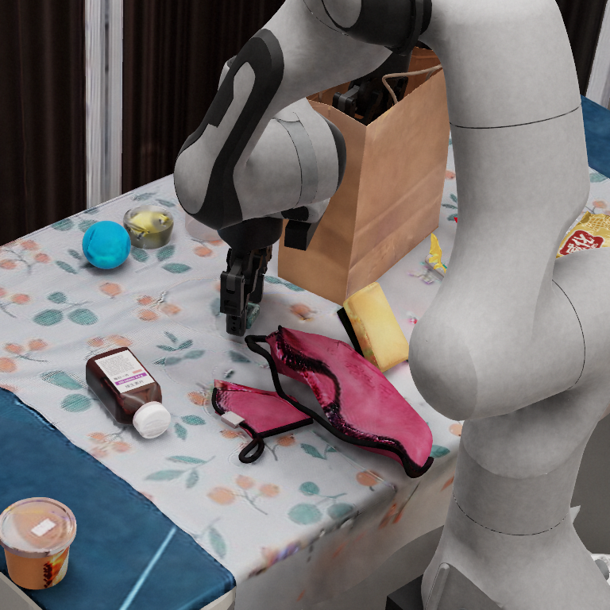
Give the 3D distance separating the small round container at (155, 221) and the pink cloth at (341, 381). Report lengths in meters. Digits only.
0.39

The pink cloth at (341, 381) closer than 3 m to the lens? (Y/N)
Y.

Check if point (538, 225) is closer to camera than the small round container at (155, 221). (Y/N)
Y.

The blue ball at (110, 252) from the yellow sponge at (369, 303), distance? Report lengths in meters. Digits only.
0.33

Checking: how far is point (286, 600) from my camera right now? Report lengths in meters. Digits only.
1.82

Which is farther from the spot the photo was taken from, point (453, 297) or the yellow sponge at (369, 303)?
yellow sponge at (369, 303)

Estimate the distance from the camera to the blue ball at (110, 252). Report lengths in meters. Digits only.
2.08

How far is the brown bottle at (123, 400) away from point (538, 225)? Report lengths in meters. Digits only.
0.61

